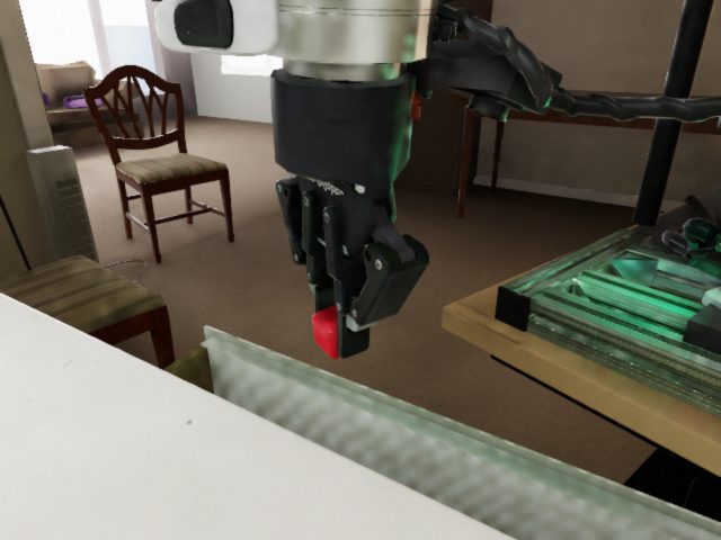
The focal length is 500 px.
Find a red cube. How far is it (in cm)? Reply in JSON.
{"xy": [328, 333], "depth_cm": 32.2}
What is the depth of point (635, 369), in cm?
43.0
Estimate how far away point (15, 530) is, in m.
0.223
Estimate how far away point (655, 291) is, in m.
0.504
